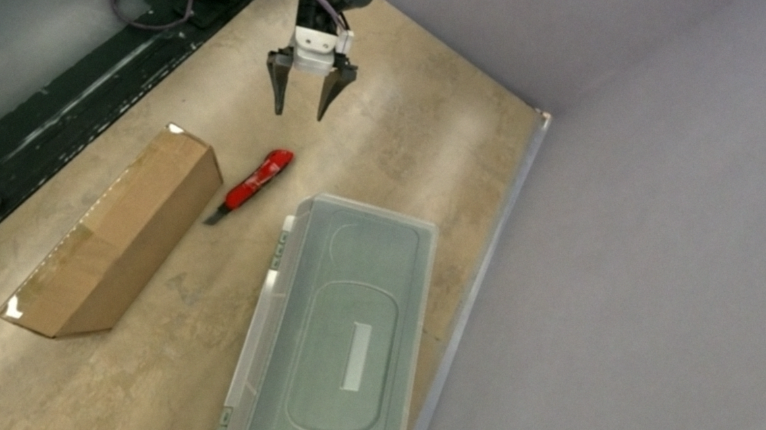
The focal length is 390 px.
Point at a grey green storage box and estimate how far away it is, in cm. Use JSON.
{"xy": [318, 392], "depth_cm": 47.2}
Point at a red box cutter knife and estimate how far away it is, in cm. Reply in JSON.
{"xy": [233, 199], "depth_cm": 67.4}
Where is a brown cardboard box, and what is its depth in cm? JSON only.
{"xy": [159, 194], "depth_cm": 48.9}
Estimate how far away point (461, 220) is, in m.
0.84
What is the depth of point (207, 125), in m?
0.71
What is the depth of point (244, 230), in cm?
67.9
